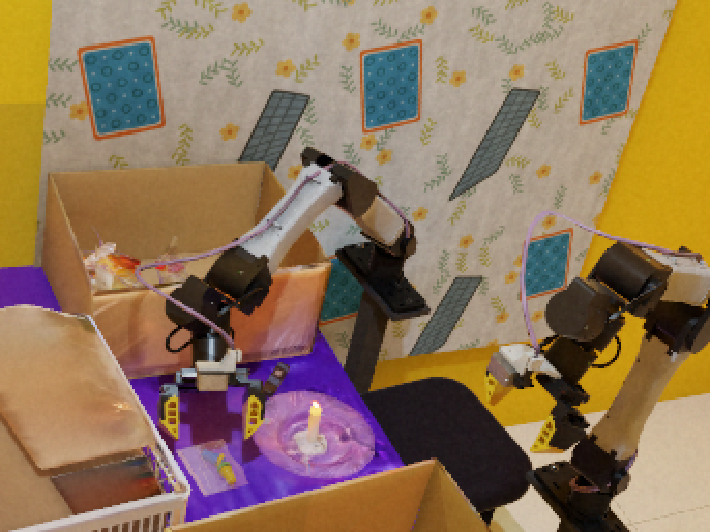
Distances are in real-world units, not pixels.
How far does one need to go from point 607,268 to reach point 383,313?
34.70 inches

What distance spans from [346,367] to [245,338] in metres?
0.444

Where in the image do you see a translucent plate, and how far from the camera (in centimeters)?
(294, 410), 209.4 centimeters

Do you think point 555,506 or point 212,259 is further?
point 212,259

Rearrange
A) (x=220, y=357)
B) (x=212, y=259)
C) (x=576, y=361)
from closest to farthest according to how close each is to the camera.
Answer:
(x=576, y=361)
(x=220, y=357)
(x=212, y=259)

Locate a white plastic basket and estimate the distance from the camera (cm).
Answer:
[3, 435], 178.4 cm

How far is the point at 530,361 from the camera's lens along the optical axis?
158.6 cm

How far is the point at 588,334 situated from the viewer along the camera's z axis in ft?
5.217

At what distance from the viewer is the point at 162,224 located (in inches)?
91.86

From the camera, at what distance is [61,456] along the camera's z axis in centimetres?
174.2

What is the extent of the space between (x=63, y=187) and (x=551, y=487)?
3.047 ft

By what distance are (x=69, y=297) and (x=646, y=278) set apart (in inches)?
38.46

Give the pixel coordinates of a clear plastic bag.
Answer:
(216,475)

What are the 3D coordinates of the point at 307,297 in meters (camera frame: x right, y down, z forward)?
(-0.077, 0.051, 2.163)

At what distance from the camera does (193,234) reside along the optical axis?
2374mm

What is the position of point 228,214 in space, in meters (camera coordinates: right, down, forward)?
(-0.223, -0.092, 2.379)

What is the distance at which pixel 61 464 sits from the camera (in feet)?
5.689

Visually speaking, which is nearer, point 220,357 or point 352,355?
point 220,357

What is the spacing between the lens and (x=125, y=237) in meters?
2.317

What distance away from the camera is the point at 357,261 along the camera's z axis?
245.4cm
